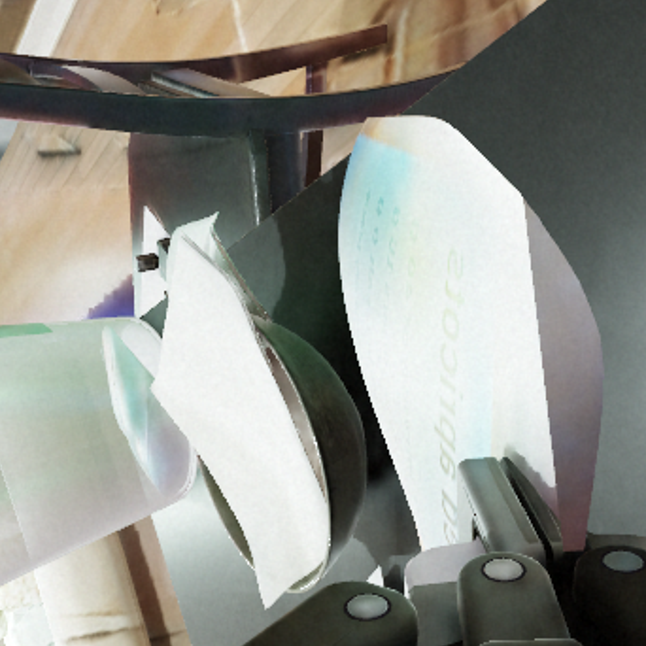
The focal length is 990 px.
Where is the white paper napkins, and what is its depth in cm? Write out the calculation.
Location: (197, 391)
Edge pixels: (166, 264), (317, 566)
Span in the image = √((317 - 166)² + (566 - 264)²) = 338 px
Physical span ≈ 19.9 cm
Distance = focal length × physical span / span in the image = 990 × 19.9 / 338 = 58.3 cm
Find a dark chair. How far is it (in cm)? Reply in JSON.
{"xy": [204, 116], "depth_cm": 117.2}
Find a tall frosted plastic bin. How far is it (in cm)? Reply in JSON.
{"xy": [8, 425], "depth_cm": 70.8}
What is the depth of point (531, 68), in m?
0.39
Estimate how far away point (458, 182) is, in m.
0.18
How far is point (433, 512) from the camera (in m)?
0.22
